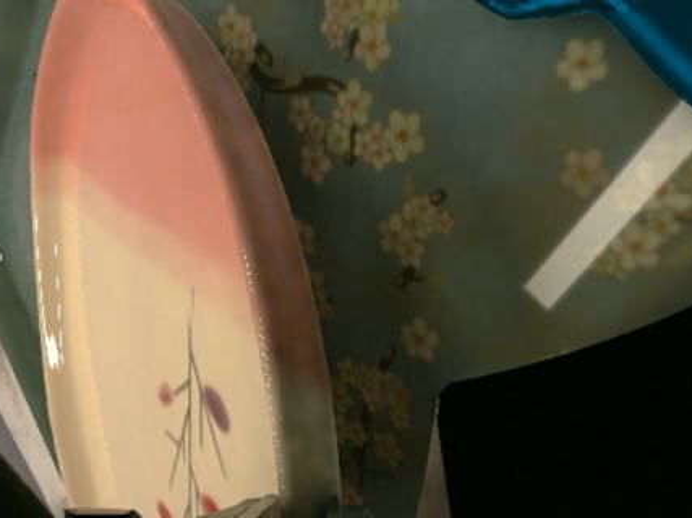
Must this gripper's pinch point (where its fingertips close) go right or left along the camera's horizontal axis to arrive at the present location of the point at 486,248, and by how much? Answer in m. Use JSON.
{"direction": "right", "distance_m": 0.036}

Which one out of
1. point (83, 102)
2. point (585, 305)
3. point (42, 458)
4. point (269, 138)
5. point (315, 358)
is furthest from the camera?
point (42, 458)

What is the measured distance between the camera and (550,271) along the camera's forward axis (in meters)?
0.12

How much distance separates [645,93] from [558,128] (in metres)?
0.02

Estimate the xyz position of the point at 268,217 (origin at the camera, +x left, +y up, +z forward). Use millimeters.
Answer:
(12, 7, 99)

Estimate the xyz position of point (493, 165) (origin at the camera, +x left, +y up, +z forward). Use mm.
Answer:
(-29, 18, 125)

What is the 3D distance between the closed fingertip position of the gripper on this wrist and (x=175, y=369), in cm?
5.9

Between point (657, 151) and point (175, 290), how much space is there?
10.3 centimetres

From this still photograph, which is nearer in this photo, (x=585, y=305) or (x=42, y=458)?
(x=585, y=305)

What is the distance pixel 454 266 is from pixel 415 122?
0.03 m

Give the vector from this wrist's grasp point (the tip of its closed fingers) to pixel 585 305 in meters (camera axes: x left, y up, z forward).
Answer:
(-0.052, 0.027, 0.014)

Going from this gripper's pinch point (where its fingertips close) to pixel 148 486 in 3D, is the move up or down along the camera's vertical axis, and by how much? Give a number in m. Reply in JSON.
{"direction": "down", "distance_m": 0.030}

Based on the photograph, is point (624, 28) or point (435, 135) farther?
point (435, 135)

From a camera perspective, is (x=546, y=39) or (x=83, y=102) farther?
(x=83, y=102)

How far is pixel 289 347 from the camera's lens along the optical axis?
0.308 ft

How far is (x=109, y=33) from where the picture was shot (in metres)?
0.17

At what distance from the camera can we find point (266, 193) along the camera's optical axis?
0.329 feet

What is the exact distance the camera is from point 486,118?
12.3cm

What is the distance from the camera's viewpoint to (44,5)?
0.24 metres

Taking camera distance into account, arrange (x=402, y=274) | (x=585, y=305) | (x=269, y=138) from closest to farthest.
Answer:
(x=585, y=305) < (x=402, y=274) < (x=269, y=138)

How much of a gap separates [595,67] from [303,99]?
7.2 cm

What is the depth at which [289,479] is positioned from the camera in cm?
9.0

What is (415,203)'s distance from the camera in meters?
0.14

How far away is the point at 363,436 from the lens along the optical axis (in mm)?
168

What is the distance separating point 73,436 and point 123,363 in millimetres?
86

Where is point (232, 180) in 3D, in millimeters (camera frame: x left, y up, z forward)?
(17, 12, 95)

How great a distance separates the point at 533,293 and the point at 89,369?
172 mm
